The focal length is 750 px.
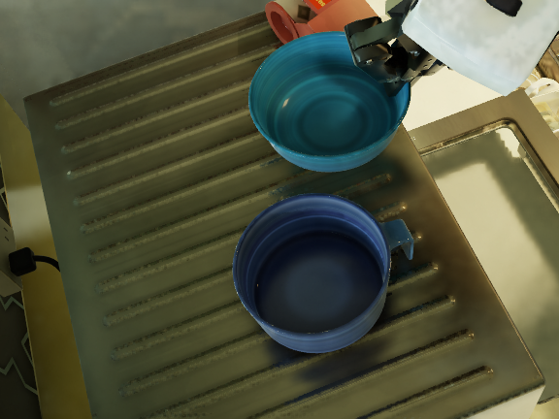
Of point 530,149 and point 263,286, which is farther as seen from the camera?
point 530,149

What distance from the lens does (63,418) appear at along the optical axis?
2.652 feet

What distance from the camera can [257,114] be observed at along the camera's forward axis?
1.804 ft

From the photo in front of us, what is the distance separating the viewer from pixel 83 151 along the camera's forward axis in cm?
65.1

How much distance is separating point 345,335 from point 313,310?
0.050m

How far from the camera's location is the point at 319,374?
52.1 centimetres

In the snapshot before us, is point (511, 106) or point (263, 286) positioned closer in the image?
point (263, 286)

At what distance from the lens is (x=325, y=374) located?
520 millimetres

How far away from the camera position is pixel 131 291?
1.889 ft

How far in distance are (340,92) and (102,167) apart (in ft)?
0.691

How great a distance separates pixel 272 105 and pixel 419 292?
0.594 feet

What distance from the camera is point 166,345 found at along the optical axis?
54.9cm

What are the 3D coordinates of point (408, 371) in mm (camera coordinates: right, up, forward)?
(88, -111, 512)

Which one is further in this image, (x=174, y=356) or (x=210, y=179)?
(x=210, y=179)

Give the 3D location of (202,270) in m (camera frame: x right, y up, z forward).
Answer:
(-0.059, -0.046, 0.576)

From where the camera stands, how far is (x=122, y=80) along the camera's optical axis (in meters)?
0.685

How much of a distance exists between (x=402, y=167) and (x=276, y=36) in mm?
184

